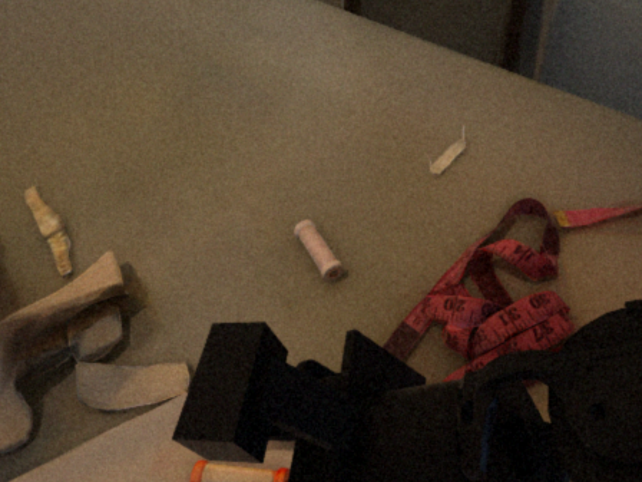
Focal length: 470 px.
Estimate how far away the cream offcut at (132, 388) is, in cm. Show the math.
Physical size: about 2.8 cm
Edge pixels: (132, 366), (132, 407)
Size in pixels = 407 - 366 = 41 px
Depth = focal length * physical size / size in pixels = 470 * 2.8 / 41 = 32.1 cm
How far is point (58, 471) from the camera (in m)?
0.304
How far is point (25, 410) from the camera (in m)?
0.330
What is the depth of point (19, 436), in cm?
32.4
